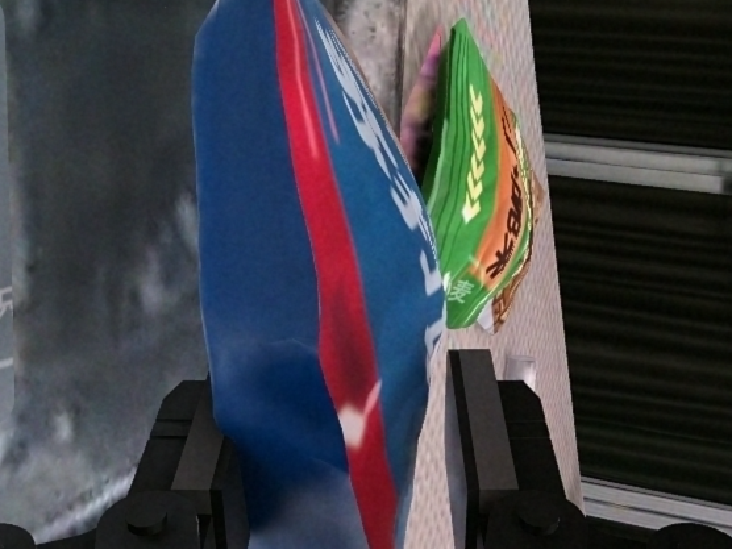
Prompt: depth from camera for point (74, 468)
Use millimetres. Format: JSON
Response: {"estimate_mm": 219}

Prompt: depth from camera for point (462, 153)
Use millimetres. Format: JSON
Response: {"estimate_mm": 380}

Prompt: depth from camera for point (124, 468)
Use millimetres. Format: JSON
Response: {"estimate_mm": 236}

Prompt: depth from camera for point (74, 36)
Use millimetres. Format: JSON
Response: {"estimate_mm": 198}

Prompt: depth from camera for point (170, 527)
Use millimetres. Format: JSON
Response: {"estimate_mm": 125}

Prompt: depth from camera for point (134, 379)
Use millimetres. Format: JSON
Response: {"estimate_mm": 235}

